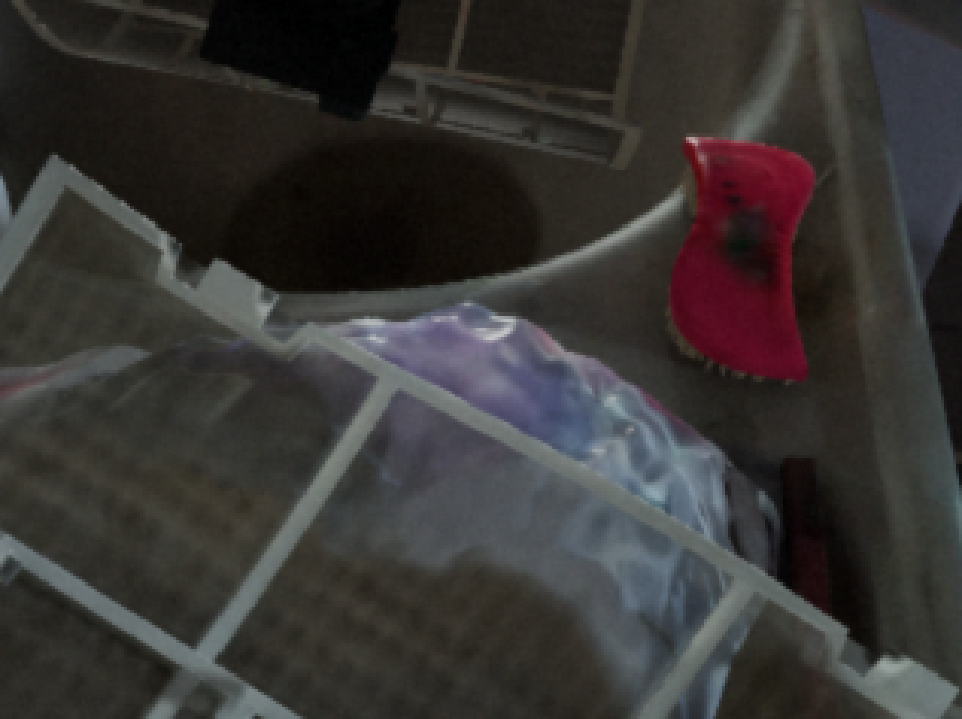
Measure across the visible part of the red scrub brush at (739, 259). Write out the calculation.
True span ≈ 3.9 cm
Endpoints: (677, 257), (791, 262)
Span in pixels = √((791 − 677)² + (262 − 257)²) = 114 px
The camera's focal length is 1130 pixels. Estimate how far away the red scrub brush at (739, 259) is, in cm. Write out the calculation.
Depth = focal length × true span ÷ span in pixels = 1130 × 3.9 ÷ 114 = 38.7 cm
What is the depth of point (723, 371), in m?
0.40
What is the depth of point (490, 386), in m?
0.32
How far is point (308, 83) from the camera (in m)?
0.42
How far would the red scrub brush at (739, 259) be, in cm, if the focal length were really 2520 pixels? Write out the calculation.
Depth = focal length × true span ÷ span in pixels = 2520 × 3.9 ÷ 114 = 86.2 cm
